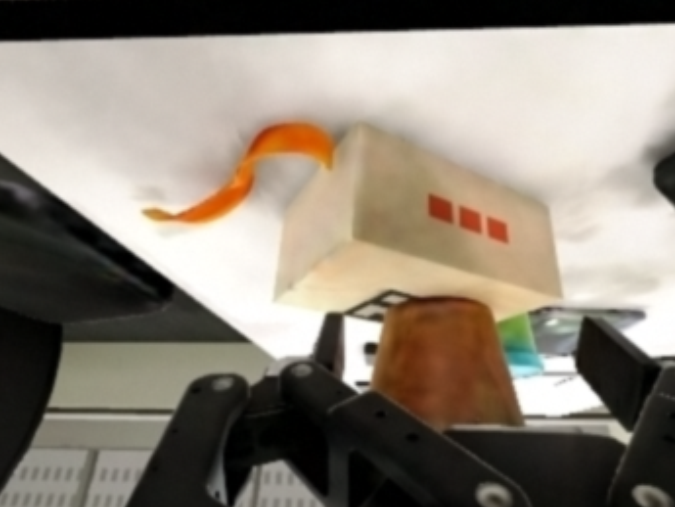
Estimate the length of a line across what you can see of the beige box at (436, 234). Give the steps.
True size ≈ 15.5 cm
Endpoints: (289, 206), (557, 257)
Size in the image = sqrt((557 - 289)^2 + (257 - 206)^2) = 273 px
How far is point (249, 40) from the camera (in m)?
0.160
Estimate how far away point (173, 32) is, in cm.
15.8
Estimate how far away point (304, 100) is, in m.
0.187
